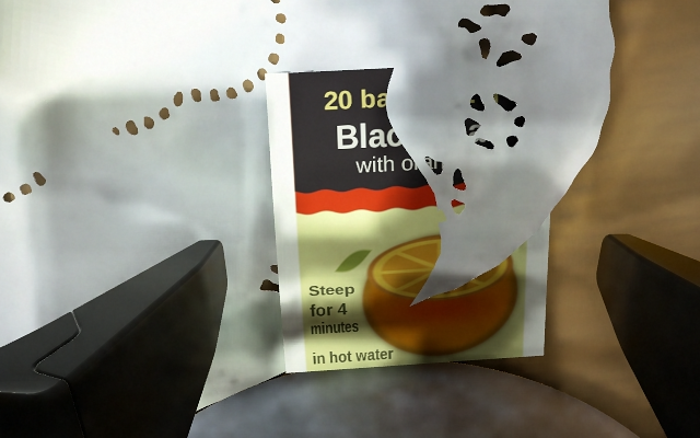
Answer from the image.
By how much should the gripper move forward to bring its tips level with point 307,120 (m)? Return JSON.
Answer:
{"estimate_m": 0.013}
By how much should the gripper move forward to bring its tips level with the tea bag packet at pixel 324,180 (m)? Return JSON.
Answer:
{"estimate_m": 0.010}
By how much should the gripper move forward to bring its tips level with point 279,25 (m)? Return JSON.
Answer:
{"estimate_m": 0.019}
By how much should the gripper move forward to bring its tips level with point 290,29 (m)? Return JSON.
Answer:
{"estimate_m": 0.019}
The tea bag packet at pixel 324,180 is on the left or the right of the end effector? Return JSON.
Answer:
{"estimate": "left"}
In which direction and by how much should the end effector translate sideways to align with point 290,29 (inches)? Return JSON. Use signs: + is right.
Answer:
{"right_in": -0.9}
